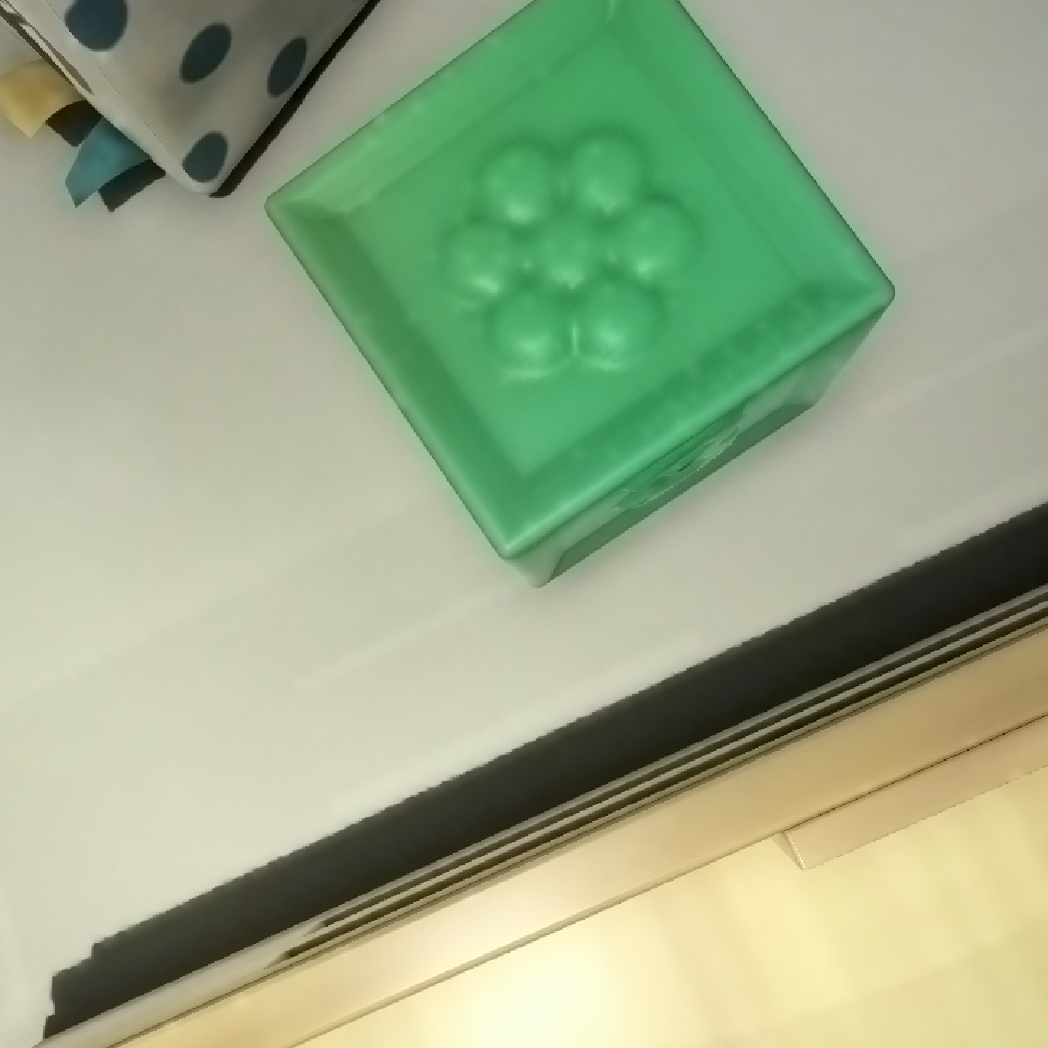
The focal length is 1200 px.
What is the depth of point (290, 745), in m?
0.201
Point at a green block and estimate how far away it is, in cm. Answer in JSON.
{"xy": [524, 217], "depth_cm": 14.3}
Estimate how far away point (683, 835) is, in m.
0.138
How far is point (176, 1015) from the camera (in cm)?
14.7
